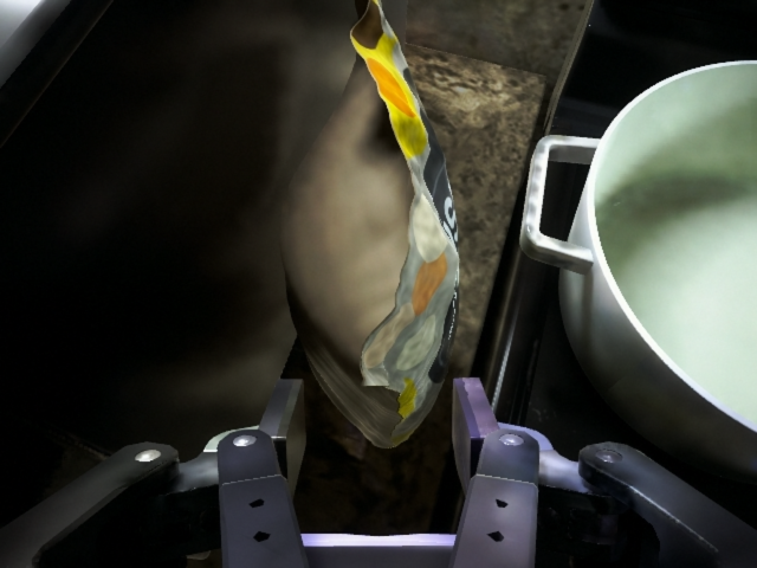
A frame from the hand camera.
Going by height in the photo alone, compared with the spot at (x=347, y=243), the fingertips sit lower.
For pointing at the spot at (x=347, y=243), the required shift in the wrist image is up.
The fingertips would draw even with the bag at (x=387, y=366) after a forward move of 2.8 centimetres.
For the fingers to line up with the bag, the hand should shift 0.3 centimetres to the right.
